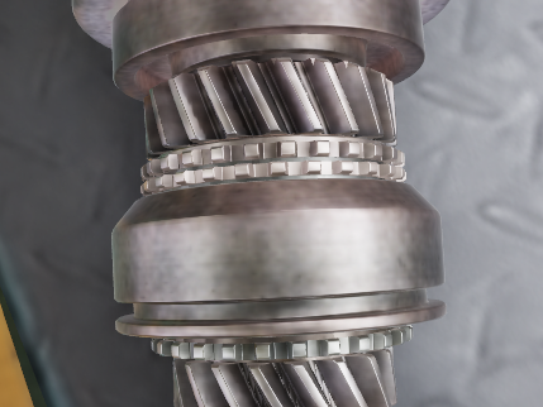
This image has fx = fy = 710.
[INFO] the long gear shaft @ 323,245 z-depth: 0.120 metres
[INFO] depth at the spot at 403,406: 0.183 metres
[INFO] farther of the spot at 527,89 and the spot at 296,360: the spot at 527,89
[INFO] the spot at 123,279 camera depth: 0.135 metres
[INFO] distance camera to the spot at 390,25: 0.132 metres
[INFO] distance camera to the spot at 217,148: 0.129 metres
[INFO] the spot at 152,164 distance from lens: 0.141 metres
